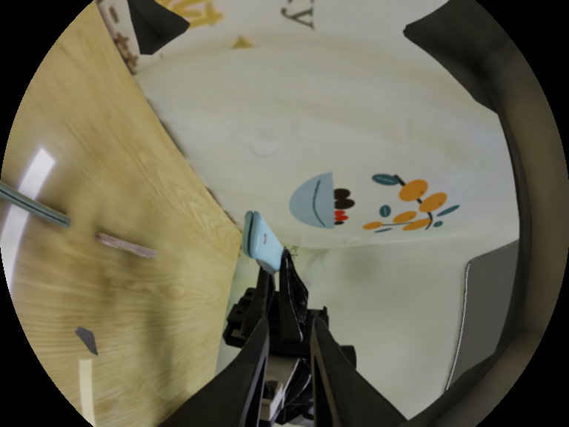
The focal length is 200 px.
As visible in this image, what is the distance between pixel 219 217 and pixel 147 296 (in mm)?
253

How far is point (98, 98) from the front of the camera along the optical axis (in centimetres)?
10.0

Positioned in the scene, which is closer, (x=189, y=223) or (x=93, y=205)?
(x=93, y=205)

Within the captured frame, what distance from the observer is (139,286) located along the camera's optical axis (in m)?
0.20

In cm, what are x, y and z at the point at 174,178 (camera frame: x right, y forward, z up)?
(-16.1, 25.4, 5.1)

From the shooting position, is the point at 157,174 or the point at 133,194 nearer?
the point at 133,194

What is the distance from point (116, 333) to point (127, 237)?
0.409 ft

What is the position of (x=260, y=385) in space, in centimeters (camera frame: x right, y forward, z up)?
(-1.1, 6.5, -7.8)

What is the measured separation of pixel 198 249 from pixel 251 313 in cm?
25.4

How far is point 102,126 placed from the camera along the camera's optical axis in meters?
0.12

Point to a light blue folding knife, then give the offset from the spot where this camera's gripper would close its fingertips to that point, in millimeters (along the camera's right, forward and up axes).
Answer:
(271, 253), offset (-11, 16, 36)

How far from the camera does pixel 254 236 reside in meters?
0.08

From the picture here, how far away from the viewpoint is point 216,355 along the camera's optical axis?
48.1cm

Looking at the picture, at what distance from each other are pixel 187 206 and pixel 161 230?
0.237ft

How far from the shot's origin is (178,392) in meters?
0.26

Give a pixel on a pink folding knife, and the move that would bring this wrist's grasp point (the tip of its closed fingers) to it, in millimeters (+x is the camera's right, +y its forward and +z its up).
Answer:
(115, 241), offset (-169, 52, 31)

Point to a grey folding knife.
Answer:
(62, 217)

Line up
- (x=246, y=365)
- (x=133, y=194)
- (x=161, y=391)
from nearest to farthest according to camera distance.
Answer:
(x=246, y=365) < (x=133, y=194) < (x=161, y=391)

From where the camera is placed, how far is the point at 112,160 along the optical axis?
0.463 ft

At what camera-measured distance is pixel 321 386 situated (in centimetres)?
6.5
